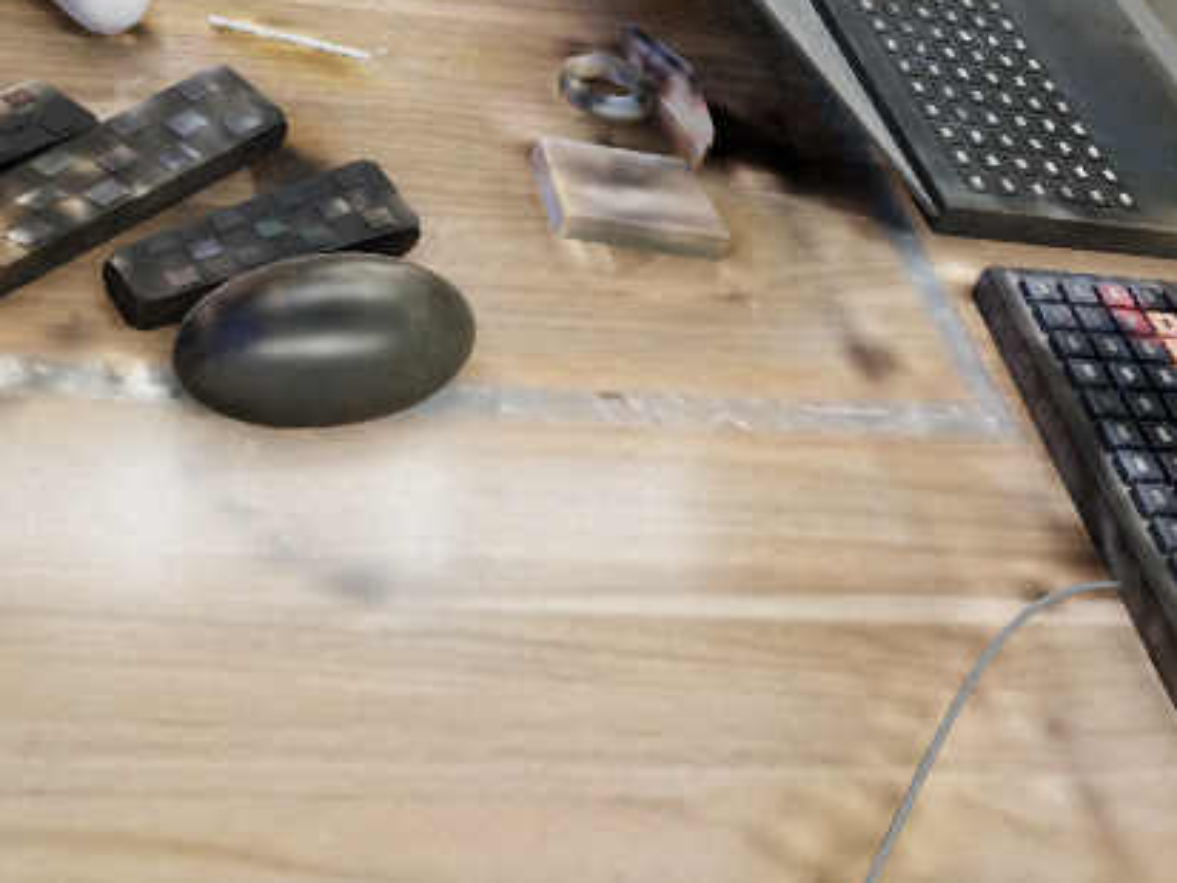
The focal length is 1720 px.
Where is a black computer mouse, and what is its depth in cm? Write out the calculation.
Position in the image: (380, 351)
Opposite edges: (174, 341), (475, 341)
Size in the image = 475 - 174 = 301 px
Actual size: about 11.3 cm
Distance from the camera = focal length * actual size / size in the image = 1720 * 11.3 / 301 = 64.6 cm
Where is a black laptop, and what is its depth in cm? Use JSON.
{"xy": [1058, 101], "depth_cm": 93.0}
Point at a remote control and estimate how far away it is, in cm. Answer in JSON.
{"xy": [21, 223], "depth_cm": 63.6}
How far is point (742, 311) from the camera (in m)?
0.746
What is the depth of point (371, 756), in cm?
52.9
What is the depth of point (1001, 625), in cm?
64.9
